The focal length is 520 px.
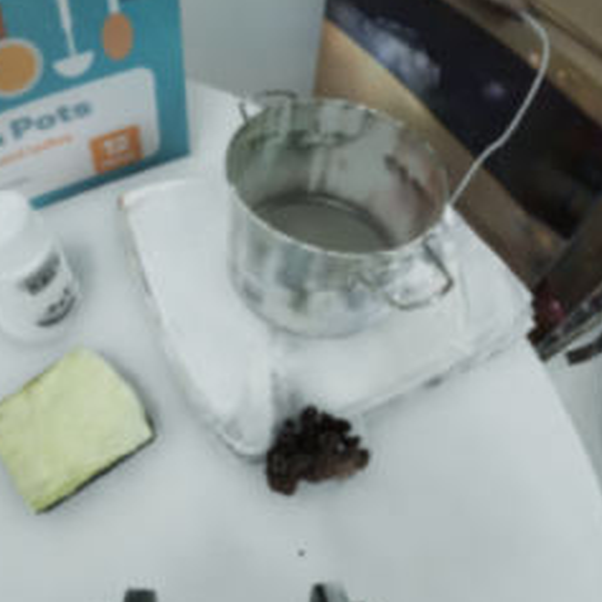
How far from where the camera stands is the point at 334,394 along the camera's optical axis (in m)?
0.222

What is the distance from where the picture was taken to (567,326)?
0.467 meters

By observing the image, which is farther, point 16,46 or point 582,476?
point 582,476

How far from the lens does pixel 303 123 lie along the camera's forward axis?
23.7 cm

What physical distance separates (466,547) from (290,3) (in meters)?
0.849

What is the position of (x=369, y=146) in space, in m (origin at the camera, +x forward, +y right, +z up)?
(0.245, 0.035, 0.075)

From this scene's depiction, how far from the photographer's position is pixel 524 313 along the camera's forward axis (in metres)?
0.261

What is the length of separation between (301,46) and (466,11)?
1.448 feet

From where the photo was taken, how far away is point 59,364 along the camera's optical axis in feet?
0.655

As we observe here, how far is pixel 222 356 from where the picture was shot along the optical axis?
0.223 m

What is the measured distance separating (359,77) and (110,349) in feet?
2.150

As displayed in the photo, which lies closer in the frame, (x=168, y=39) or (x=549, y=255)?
(x=168, y=39)

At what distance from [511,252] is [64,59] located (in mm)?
546

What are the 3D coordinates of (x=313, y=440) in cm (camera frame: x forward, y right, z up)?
(19.8, 0.6, -5.5)

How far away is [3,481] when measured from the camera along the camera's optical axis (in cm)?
18.7

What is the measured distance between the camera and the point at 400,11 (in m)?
0.599

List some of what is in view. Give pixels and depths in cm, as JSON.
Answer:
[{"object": "small steel pot", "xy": [318, 207], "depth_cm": 28.1}, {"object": "yellow sponge", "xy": [59, 405], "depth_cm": 18.9}]
